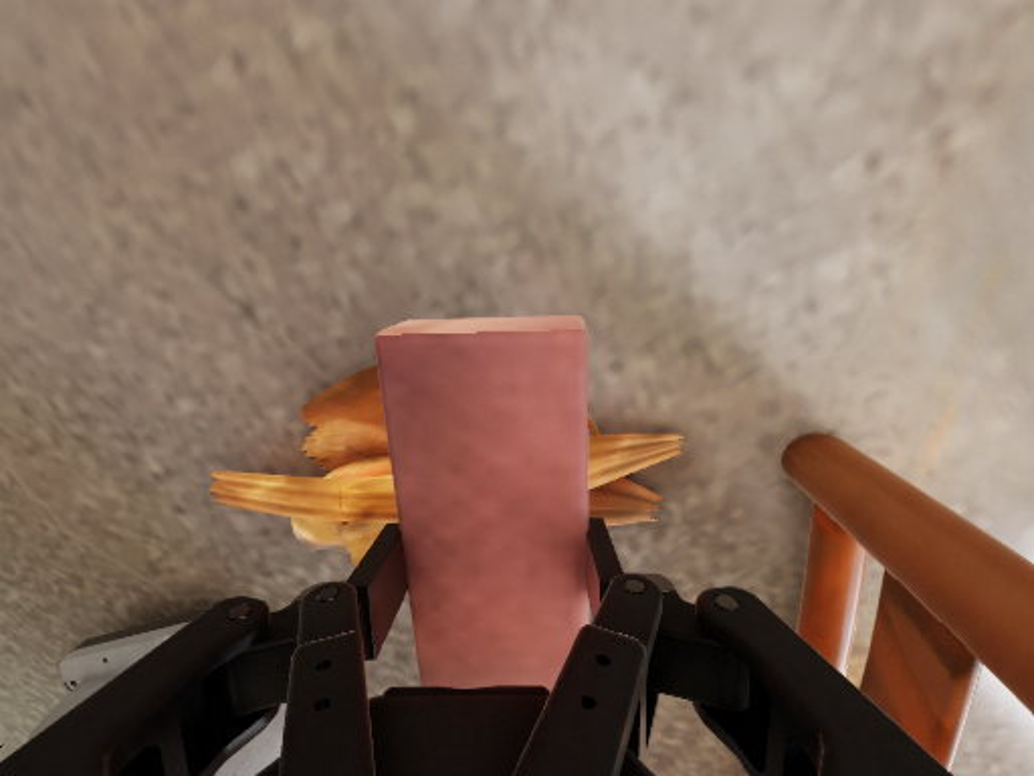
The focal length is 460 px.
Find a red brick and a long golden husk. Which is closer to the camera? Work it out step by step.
Red brick: at (503, 591), depth ≈ 14.6 cm
Long golden husk: at (285, 502), depth ≈ 29.1 cm
Compare the depths: 14.6 < 29.1
Answer: red brick
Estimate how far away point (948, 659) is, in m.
0.17
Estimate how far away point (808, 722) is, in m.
0.07
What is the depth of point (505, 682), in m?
0.16
